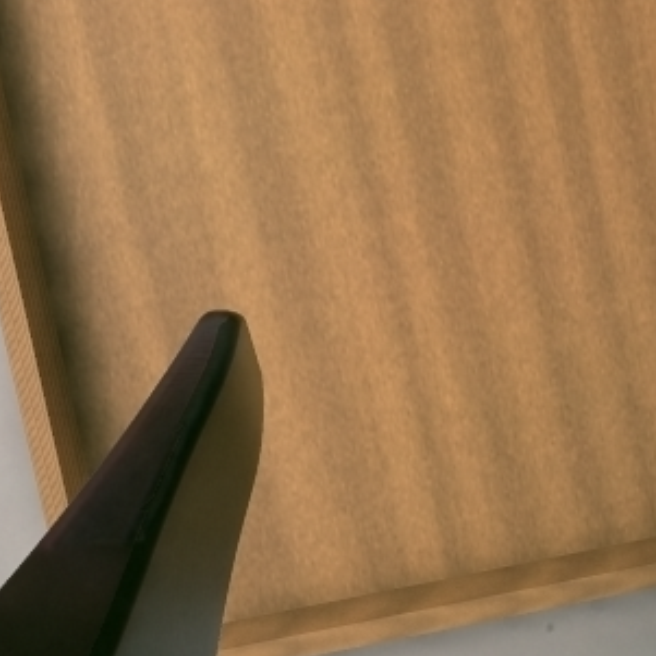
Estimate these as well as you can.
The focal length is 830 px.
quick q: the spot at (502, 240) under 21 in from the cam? Yes
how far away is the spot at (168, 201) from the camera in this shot Roughly 11.1 in
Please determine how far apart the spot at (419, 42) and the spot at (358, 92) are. Roughly 1.0 in
